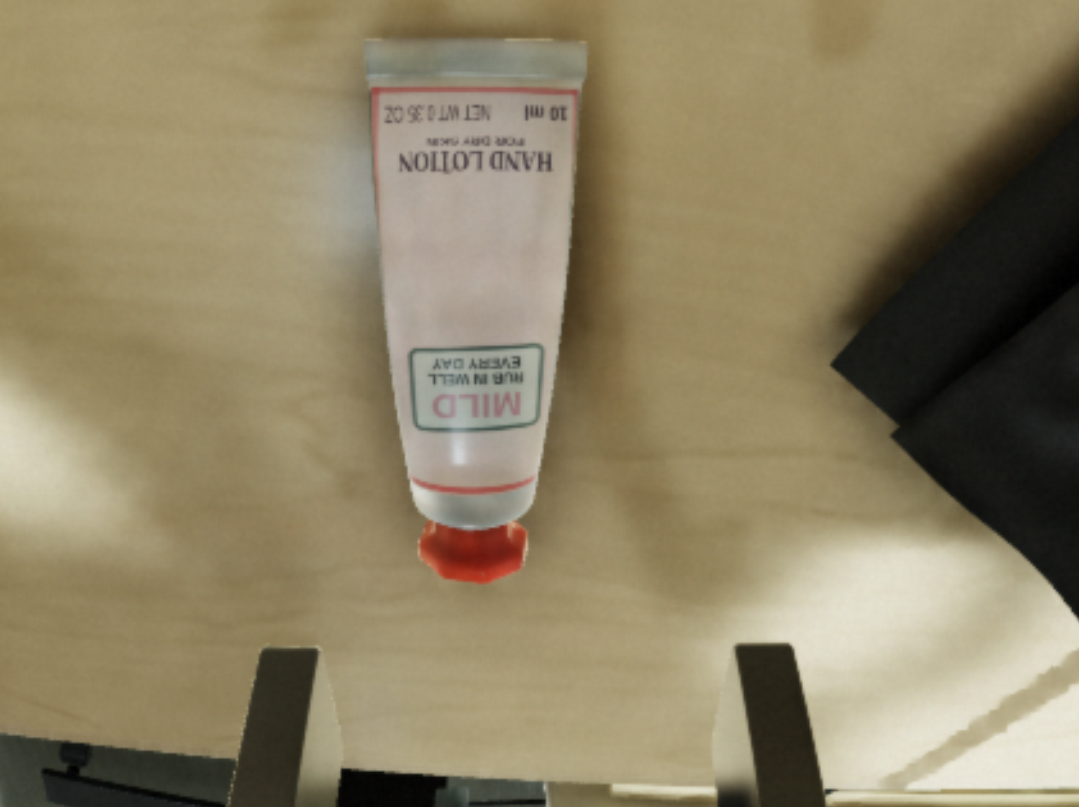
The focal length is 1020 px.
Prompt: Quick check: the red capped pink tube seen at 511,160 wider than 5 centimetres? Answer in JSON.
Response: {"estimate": false}

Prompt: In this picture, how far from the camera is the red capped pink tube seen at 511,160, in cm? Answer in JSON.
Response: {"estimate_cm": 13.0}

